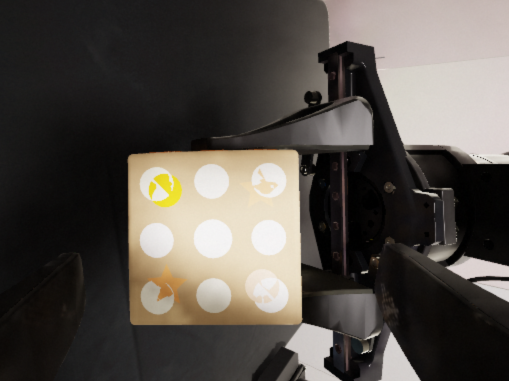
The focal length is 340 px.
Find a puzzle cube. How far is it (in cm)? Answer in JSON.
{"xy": [219, 267], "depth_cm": 11.0}
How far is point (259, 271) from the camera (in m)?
0.108
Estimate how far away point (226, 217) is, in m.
0.110
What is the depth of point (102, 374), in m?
0.312
